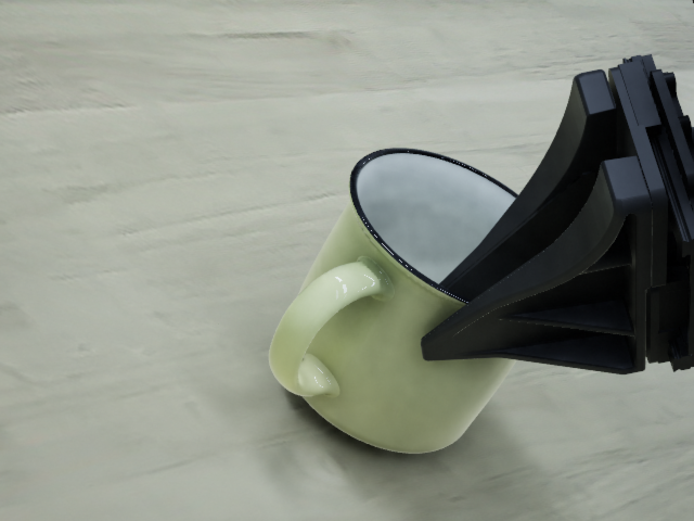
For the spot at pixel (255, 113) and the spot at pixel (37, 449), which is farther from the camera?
spot at pixel (255, 113)

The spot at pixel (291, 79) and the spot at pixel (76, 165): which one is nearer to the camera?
spot at pixel (76, 165)

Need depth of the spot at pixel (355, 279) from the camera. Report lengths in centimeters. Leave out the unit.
68.0

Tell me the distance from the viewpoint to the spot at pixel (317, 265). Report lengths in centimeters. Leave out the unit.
72.8

